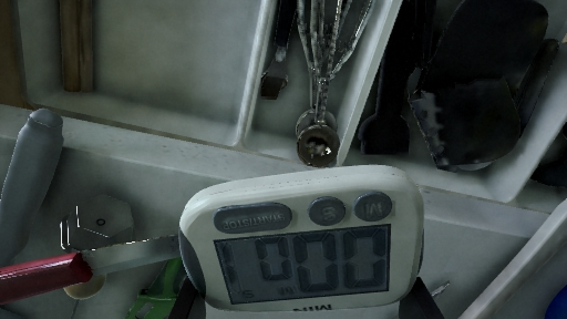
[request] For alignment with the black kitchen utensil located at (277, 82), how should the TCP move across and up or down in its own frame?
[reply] It's 0.014 m to the left and 0.069 m up.
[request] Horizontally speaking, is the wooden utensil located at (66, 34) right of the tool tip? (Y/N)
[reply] N.
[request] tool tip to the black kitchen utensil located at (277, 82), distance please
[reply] It measures 0.218 m.
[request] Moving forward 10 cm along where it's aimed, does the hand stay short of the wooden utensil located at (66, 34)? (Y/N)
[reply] Y.
